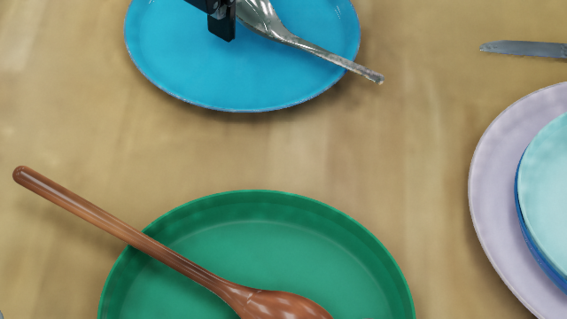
Give the depth of the brown wooden spoon at x=274, y=307 relative to the camera.
Approx. 582 millimeters.
How far apart, point to point, are the brown wooden spoon at x=274, y=307 and the silver spoon at x=260, y=15?
Approx. 271 millimeters.
Need depth of the surface at x=200, y=1 from the camera.
Approx. 684 millimeters.
If I'm looking through this camera, how far away is the silver spoon at x=260, y=15?
Approx. 769 millimeters.
how far apart the knife at x=538, y=50 and the surface at x=326, y=213
Approx. 243 millimeters.
Tell me how much more distant the knife at x=538, y=50 is than the surface at x=326, y=213.
Approx. 131 millimeters.
How much distance separates the camera from the surface at x=272, y=235?
Approx. 643 millimeters.
Would you say the surface at x=508, y=248 or the surface at x=184, y=8 is farther from the camera?
The surface at x=184, y=8.
